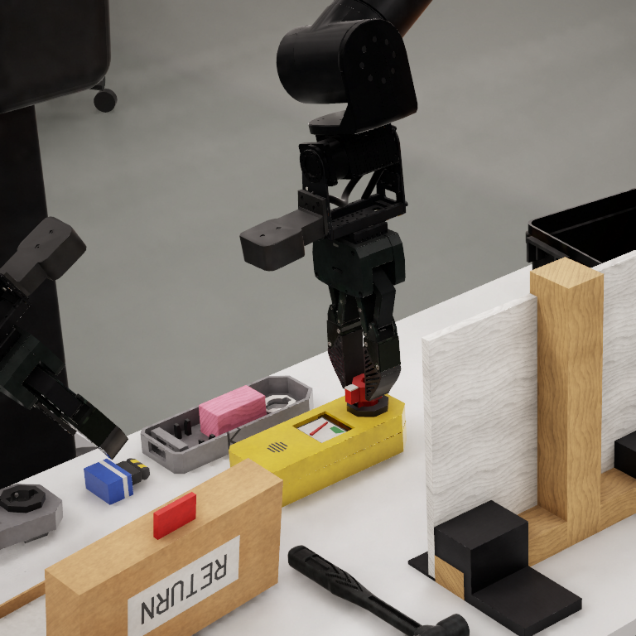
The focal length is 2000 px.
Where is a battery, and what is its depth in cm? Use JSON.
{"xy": [109, 490], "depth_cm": 198.1}
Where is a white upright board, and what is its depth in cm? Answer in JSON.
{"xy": [508, 411], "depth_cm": 182.3}
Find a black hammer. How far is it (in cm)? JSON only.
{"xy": [318, 566], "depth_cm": 184.0}
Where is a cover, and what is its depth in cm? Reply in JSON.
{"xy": [300, 456], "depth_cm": 196.8}
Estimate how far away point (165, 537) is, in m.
1.694
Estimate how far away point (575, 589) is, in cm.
181.8
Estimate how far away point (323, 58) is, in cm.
186.0
